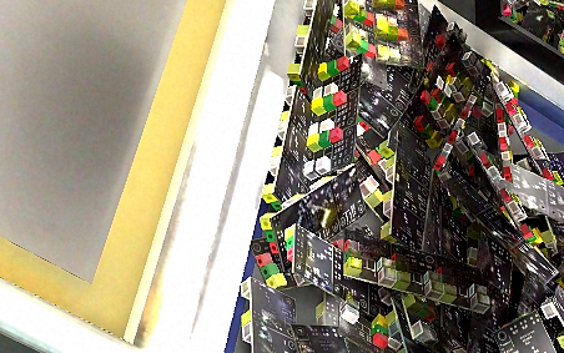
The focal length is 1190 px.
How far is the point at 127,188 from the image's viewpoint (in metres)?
0.748

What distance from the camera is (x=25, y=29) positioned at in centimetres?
76.4

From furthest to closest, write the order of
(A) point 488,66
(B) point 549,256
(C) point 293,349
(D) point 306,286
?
(A) point 488,66
(B) point 549,256
(D) point 306,286
(C) point 293,349

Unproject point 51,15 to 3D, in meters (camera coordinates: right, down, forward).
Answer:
(-0.150, -0.105, 0.783)

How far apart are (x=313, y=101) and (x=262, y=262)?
15.8 cm

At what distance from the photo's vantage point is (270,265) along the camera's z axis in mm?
791

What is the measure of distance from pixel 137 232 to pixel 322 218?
0.502 ft

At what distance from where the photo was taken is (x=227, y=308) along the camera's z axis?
74.0 cm

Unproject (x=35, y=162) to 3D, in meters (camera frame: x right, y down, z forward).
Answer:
(-0.147, -0.008, 0.716)

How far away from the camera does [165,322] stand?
2.262 ft

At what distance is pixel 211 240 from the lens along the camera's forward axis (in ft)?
2.432

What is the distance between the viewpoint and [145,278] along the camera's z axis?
0.712 metres

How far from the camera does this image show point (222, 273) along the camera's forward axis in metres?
0.752

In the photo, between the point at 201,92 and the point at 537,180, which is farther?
the point at 537,180

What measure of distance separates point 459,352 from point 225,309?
0.190m

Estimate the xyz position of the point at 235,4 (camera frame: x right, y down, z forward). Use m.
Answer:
(-0.034, -0.125, 0.868)

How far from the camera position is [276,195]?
81.2 centimetres

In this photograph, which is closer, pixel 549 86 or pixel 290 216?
pixel 290 216

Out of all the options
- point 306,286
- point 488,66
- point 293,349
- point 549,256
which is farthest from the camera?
point 488,66

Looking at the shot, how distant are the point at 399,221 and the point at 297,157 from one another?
0.086 meters

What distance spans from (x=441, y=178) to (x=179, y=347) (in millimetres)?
311

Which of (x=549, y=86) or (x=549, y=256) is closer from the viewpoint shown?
(x=549, y=256)

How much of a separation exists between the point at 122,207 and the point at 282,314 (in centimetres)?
12.6
